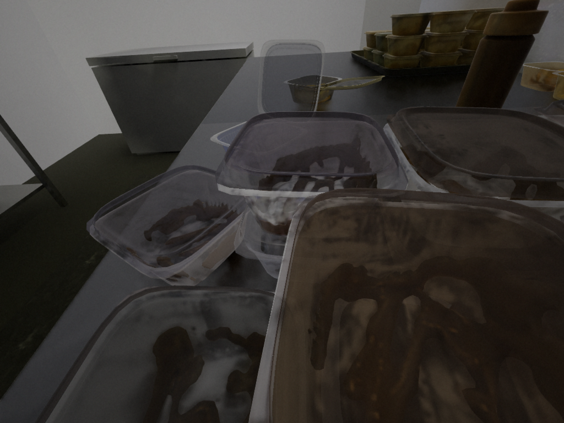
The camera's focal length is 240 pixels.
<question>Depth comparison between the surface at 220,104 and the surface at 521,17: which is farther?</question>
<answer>surface at 220,104</answer>
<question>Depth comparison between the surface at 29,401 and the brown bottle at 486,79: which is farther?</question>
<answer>brown bottle at 486,79</answer>
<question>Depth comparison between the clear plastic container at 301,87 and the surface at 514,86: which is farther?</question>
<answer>surface at 514,86</answer>
